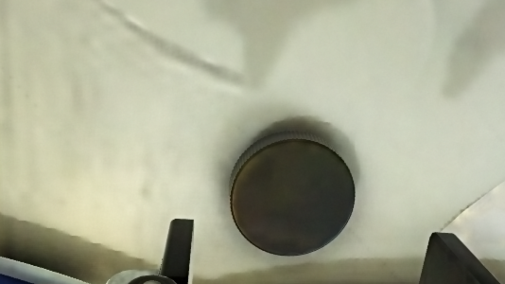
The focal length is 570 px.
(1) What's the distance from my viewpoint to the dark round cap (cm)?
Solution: approximately 22.7 centimetres
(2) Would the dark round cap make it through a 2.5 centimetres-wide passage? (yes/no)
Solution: no
